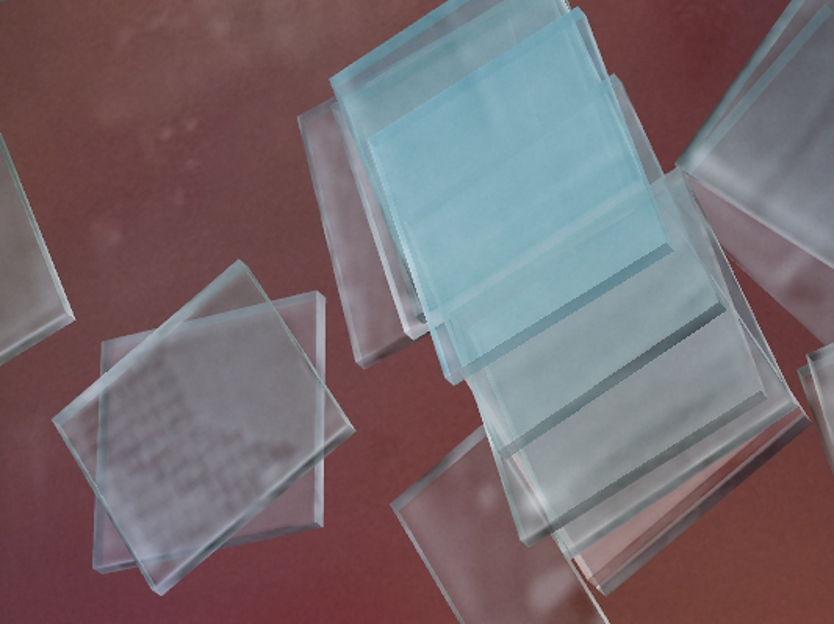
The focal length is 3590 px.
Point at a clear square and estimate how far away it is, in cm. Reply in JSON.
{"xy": [237, 427], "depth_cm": 69.9}
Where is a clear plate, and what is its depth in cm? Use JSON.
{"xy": [607, 327], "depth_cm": 65.7}
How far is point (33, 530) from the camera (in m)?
0.721
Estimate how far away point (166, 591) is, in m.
0.701
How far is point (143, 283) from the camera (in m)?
0.734
